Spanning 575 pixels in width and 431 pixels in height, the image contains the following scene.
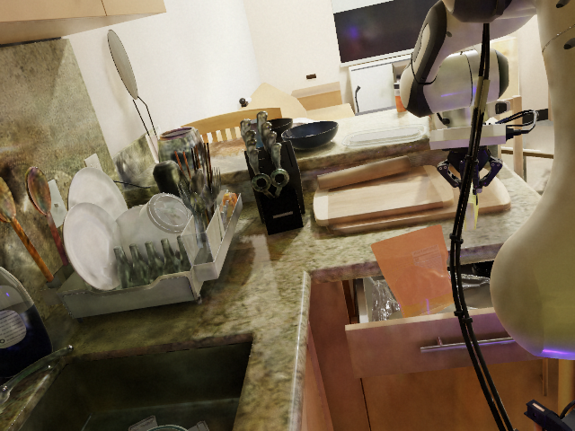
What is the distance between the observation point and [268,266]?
1132 millimetres

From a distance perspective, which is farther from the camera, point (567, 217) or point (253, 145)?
point (253, 145)

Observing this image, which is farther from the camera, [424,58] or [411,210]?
[411,210]

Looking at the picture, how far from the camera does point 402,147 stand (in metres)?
1.417

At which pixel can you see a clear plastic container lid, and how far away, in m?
(360, 142), 1.468 m

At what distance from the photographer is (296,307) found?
0.951 meters

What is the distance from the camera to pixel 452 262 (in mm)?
533

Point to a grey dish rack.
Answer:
(153, 278)

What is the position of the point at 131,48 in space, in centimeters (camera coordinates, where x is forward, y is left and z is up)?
(184.5, 59.1, 63.2)

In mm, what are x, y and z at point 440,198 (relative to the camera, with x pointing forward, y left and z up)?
(1195, -376, 41)

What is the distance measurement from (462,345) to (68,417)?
2.498 feet

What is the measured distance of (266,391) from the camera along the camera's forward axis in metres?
0.755

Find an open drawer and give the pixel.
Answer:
[397,333]

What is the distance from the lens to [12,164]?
108.4 centimetres

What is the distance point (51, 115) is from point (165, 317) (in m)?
0.636

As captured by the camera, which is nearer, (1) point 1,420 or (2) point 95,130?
(1) point 1,420

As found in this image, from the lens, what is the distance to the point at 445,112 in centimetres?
96.4

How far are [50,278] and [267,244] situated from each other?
0.501 m

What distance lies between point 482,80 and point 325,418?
0.912 metres

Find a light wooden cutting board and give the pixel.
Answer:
(380,202)

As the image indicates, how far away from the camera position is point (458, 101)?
843 mm
